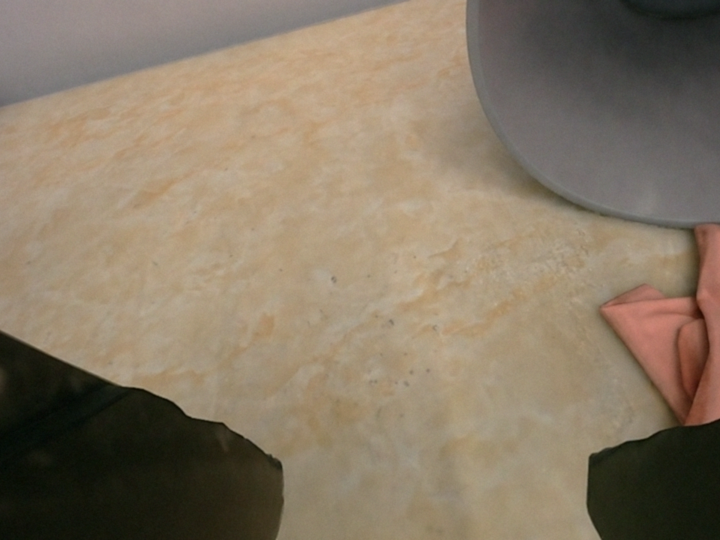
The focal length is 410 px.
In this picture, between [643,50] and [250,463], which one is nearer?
[250,463]

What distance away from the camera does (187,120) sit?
1.534ft

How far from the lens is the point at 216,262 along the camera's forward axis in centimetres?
33.5

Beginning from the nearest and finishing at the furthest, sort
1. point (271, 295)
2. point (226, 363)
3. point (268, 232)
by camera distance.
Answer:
point (226, 363) → point (271, 295) → point (268, 232)

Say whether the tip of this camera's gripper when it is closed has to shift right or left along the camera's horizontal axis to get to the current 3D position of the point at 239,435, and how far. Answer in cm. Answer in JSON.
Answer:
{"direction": "left", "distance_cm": 2.9}

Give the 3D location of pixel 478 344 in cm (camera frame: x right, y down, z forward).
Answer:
(7.4, 4.6, 24.4)

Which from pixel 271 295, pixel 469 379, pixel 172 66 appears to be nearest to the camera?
pixel 469 379

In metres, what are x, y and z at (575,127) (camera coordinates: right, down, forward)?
(0.165, -0.109, 0.296)

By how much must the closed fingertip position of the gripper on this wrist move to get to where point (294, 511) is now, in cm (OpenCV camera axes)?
(-4.7, 9.9, 14.9)

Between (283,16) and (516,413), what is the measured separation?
54.1 cm

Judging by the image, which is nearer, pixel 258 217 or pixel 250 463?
pixel 250 463

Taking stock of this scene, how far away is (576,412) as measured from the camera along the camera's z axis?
210 mm

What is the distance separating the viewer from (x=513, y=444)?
209 millimetres

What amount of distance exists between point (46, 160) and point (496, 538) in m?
0.564

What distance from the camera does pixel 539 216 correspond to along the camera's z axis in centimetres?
28.6

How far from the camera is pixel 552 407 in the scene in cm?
21.4

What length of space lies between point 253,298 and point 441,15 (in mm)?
408

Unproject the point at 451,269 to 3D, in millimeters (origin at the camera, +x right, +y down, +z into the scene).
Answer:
(65, 0, 279)

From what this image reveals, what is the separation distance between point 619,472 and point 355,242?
0.263m

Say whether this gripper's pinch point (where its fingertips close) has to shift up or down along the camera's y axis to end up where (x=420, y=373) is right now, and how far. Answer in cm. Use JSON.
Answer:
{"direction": "down", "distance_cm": 3.4}

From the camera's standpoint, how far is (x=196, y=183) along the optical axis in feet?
1.312

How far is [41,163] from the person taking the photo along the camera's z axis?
48.3 cm

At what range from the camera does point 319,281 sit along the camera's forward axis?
300mm

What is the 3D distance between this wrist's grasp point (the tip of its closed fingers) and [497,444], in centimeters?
16.7

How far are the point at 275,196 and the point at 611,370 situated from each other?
0.942ft

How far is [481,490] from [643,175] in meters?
0.241

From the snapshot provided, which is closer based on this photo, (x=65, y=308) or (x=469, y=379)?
(x=469, y=379)
